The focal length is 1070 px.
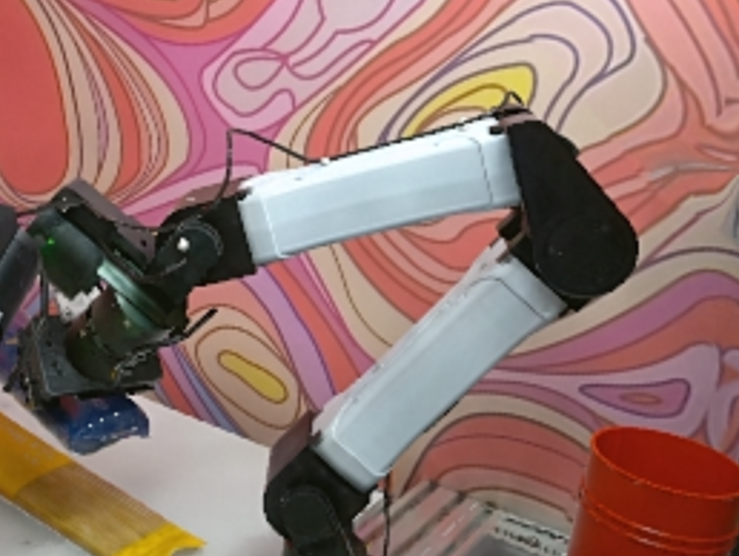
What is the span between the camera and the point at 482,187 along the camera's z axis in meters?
0.718

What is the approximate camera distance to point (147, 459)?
1050 millimetres

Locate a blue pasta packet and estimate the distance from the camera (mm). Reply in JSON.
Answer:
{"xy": [78, 425], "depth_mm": 808}

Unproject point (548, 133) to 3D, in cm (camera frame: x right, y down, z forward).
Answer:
(10.8, -9.1, 69.3)

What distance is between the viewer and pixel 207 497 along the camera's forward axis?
39.52 inches

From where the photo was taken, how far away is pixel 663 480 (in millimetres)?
909

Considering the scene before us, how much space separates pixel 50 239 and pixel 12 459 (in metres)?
0.315

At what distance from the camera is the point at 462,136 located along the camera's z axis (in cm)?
71.7

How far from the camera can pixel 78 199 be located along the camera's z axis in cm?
71.7

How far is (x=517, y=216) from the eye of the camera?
0.773 metres

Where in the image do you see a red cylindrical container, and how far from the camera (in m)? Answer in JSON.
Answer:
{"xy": [628, 523], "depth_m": 0.814}

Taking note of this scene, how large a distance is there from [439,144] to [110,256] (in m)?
0.235

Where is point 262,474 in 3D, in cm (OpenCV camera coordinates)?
(-10.9, 19.4, 106.8)

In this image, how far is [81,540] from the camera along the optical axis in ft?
2.855
